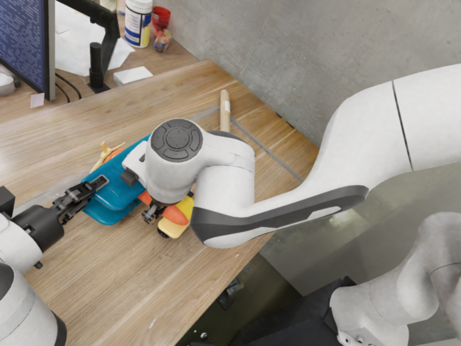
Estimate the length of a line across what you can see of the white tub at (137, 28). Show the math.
Physical size: about 10.4 cm
Edge pixels: (125, 23), (150, 24)
Size in pixels = sqrt((150 - 125)^2 + (24 - 23)^2) = 25 px
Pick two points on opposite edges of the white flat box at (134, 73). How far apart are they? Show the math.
Physical size: about 13.7 cm
Edge pixels: (113, 80), (148, 70)
Size in pixels = sqrt((148 - 113)^2 + (80 - 70)^2) = 36 px
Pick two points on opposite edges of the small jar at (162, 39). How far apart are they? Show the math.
Physical size: about 10.3 cm
Edge pixels: (157, 51), (167, 29)
Size in pixels = sqrt((167 - 157)^2 + (51 - 29)^2) = 24 px
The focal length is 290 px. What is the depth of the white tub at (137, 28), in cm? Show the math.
Depth = focal length * physical size / size in pixels = 290 * 10.4 / 25 = 120.6 cm
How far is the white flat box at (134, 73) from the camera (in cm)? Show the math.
Depth = focal length * physical size / size in pixels = 290 * 13.7 / 36 = 110.4 cm
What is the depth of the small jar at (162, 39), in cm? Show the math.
Depth = focal length * physical size / size in pixels = 290 * 10.3 / 24 = 124.5 cm
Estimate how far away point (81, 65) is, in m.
1.079
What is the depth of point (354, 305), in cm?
71.9
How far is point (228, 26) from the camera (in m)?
1.216
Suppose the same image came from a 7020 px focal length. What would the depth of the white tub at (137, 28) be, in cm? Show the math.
Depth = focal length * physical size / size in pixels = 7020 * 10.4 / 25 = 2920.3 cm
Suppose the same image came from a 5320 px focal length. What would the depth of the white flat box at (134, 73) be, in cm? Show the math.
Depth = focal length * physical size / size in pixels = 5320 * 13.7 / 36 = 2024.6 cm
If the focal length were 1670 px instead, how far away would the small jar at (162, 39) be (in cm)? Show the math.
Depth = focal length * physical size / size in pixels = 1670 * 10.3 / 24 = 716.7 cm
